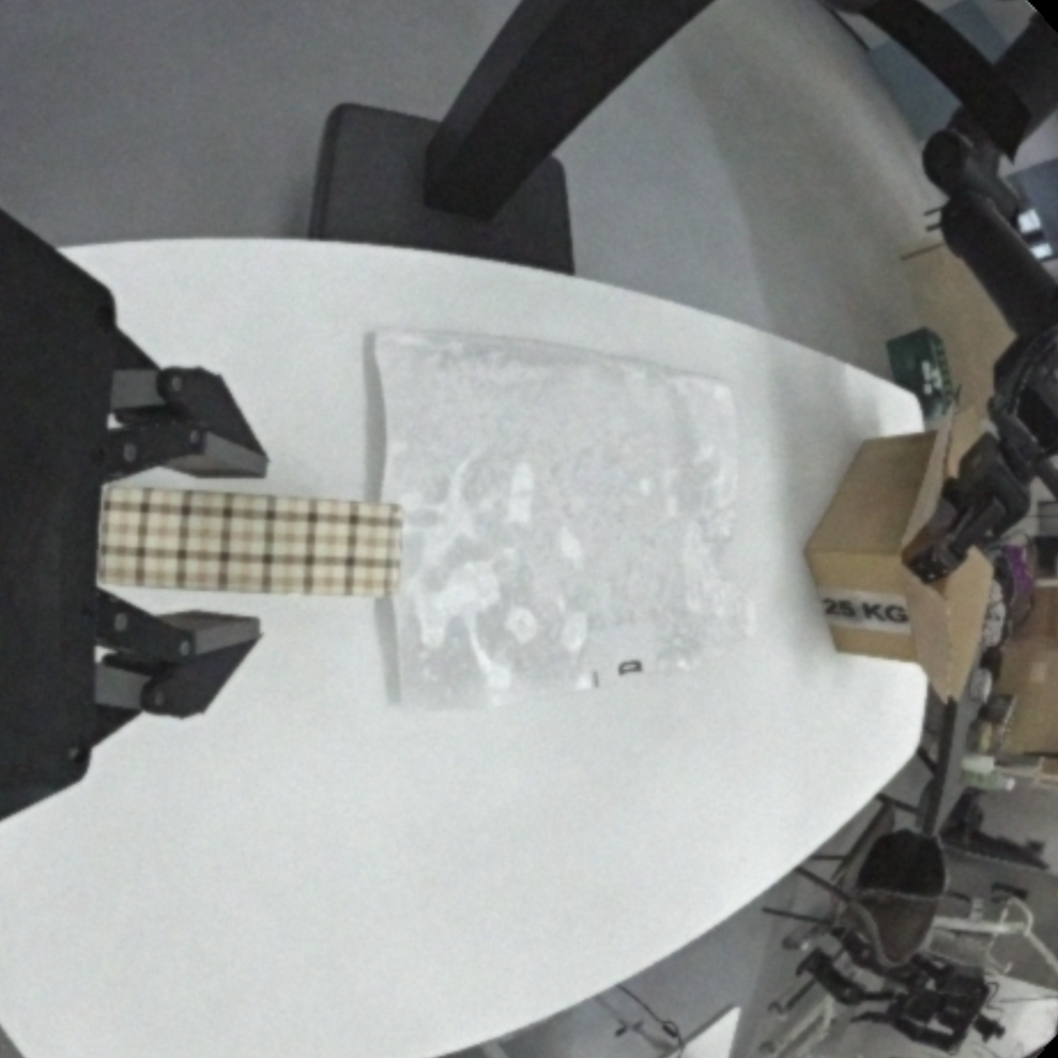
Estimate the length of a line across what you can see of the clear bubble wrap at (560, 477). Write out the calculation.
Actual size ≈ 21.2 cm
Edges: (547, 342), (581, 691)
Size in pixels = √((581 - 547)² + (691 - 342)²) = 351 px
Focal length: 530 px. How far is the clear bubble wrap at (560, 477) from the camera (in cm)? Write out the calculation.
Depth = focal length × actual size / size in pixels = 530 × 21.2 / 351 = 32.0 cm
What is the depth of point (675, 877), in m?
0.370
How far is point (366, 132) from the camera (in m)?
0.848
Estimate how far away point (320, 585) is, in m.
0.164
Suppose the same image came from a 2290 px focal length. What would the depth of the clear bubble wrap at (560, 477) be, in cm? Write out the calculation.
Depth = focal length × actual size / size in pixels = 2290 × 21.2 / 351 = 138.3 cm
